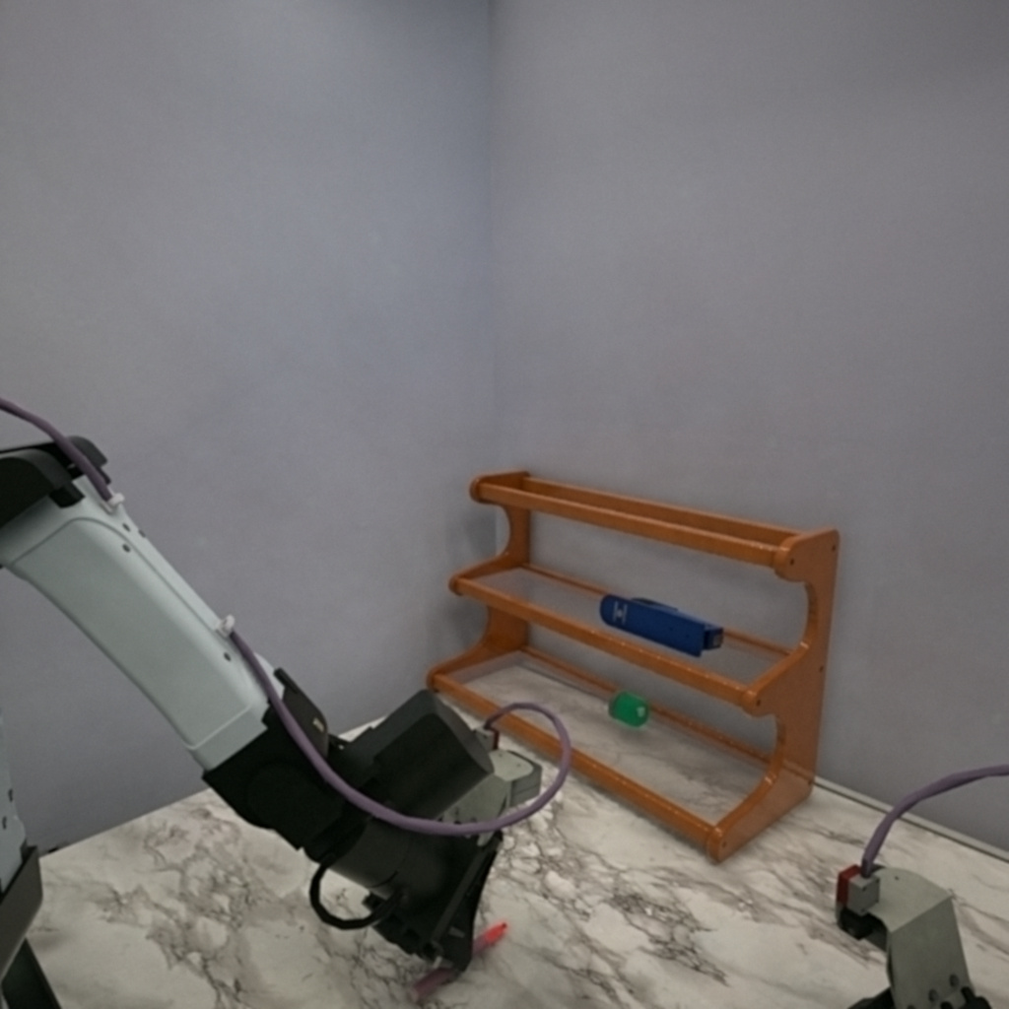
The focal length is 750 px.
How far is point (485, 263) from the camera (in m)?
1.13
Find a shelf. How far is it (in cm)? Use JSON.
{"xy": [680, 751], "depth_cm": 88.5}
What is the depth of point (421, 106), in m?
1.01
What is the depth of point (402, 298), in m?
1.03
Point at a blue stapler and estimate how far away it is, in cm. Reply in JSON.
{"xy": [640, 623], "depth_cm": 87.4}
